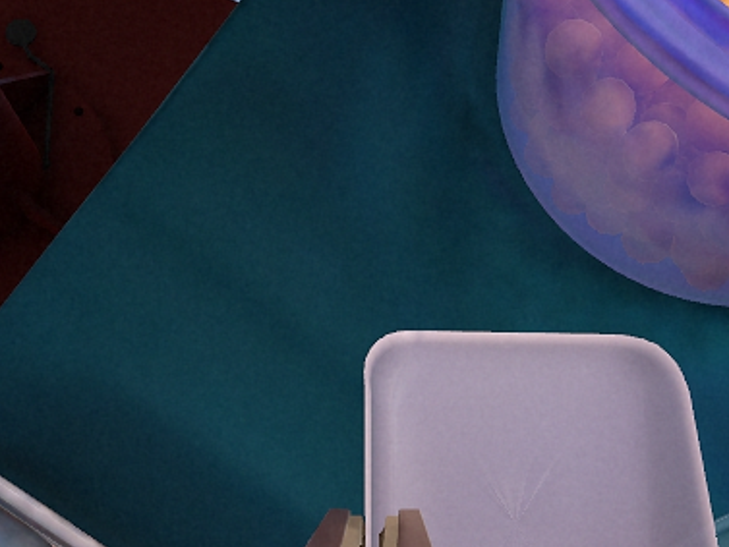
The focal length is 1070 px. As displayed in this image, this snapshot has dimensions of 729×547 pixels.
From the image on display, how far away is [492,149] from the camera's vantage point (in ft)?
1.317

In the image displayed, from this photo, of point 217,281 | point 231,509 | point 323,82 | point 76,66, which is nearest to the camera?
point 231,509

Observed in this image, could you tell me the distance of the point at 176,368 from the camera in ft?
1.220

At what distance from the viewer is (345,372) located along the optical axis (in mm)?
373

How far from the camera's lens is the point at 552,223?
393mm

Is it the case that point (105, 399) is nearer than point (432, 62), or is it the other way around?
point (105, 399)

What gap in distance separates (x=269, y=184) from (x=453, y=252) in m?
0.071

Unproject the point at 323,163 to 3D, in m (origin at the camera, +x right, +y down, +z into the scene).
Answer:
(-0.015, -0.041, 0.397)

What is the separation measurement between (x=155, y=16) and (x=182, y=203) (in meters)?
0.688

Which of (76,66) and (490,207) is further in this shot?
(76,66)

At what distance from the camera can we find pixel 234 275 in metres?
0.383

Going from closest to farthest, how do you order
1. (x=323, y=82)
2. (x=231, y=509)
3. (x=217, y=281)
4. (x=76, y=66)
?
(x=231, y=509), (x=217, y=281), (x=323, y=82), (x=76, y=66)

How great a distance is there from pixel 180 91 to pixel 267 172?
0.152 feet

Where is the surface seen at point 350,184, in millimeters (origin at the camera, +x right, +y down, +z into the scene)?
(-5, -33, 395)

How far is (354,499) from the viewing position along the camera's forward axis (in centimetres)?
36.0

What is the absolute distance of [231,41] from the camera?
412mm

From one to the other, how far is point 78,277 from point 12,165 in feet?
1.772

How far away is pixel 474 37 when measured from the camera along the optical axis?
416 mm

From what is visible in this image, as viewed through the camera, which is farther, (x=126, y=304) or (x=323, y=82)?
(x=323, y=82)

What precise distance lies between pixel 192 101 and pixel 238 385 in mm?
110

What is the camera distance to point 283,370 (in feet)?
1.223

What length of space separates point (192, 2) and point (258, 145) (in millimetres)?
682

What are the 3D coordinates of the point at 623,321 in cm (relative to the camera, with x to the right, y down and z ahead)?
(9.3, 1.7, 38.2)
